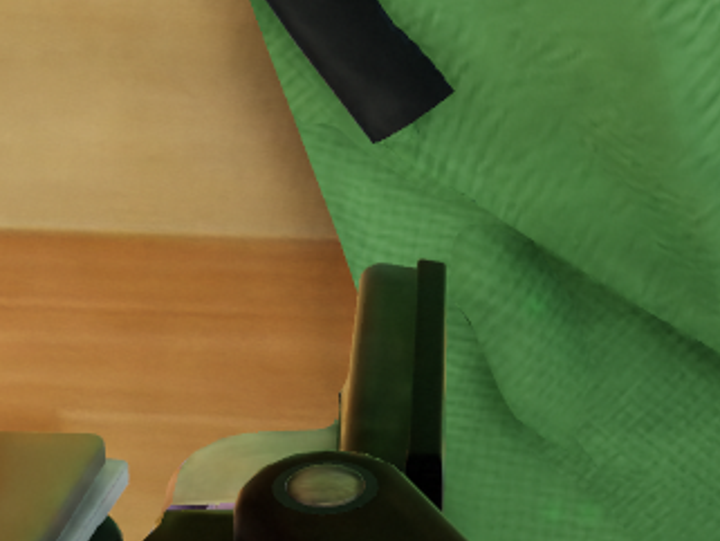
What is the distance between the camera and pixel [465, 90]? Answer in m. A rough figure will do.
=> Roughly 0.24 m
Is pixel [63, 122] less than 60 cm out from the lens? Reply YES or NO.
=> YES
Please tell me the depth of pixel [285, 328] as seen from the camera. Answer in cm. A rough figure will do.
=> Roughly 28 cm
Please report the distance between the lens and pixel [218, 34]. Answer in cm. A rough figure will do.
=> Roughly 26 cm
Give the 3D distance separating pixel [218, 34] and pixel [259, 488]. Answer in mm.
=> Roughly 150 mm
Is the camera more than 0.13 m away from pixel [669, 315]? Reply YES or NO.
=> YES
